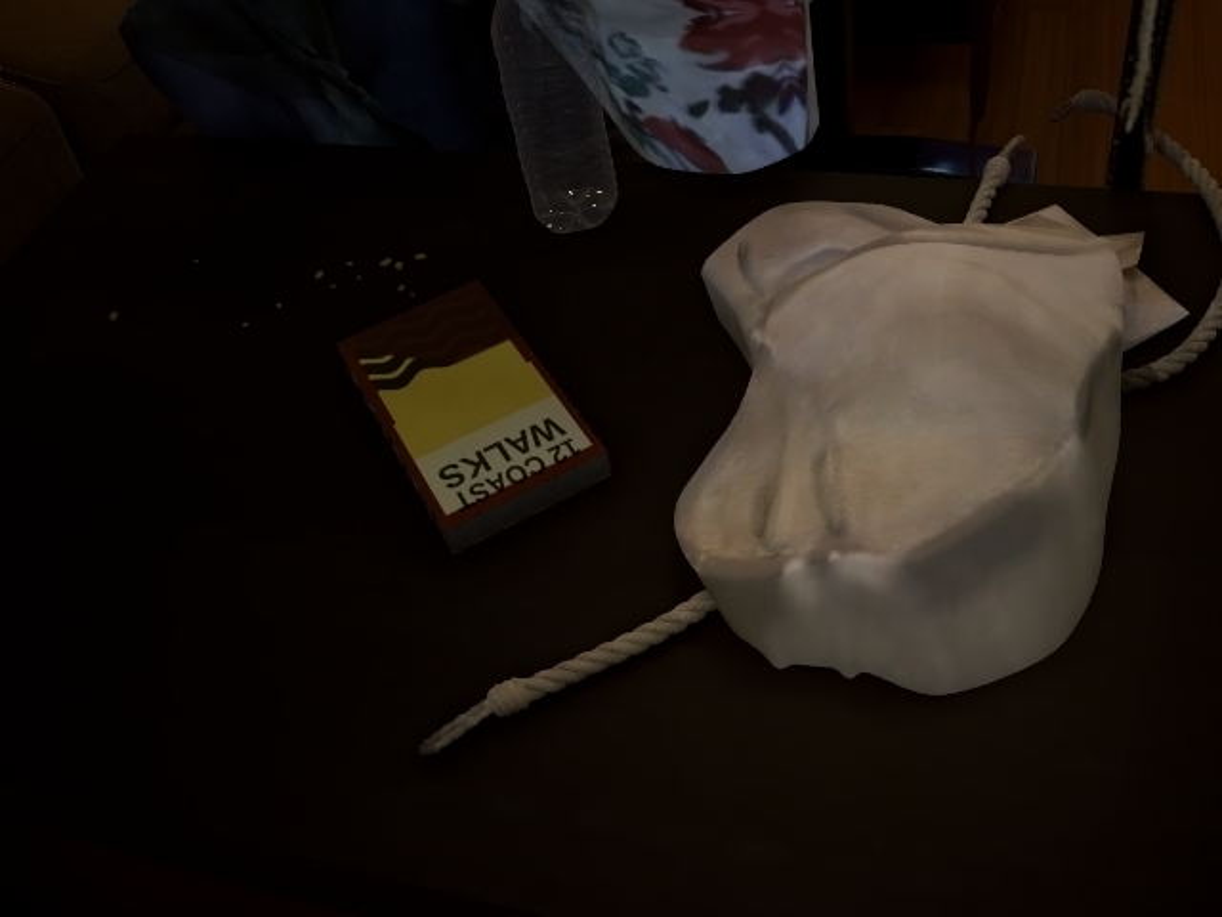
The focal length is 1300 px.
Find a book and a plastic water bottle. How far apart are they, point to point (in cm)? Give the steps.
Book: at (451, 430), depth ≈ 75.8 cm
Plastic water bottle: at (583, 178), depth ≈ 86.4 cm
Difference across the image ≈ 18.5 cm
Depth difference = 86.4 - 75.8 = 10.6 cm
Total distance = √(difference across the image² + depth difference²) = √(18.5² + 10.6²) = 21.3 cm
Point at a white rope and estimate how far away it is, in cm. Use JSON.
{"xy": [1158, 369], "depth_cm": 72.4}
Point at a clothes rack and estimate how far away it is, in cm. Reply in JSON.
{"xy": [1127, 149], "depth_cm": 83.0}
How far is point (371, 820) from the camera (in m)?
0.616
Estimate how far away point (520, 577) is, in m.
0.703
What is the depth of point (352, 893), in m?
0.624
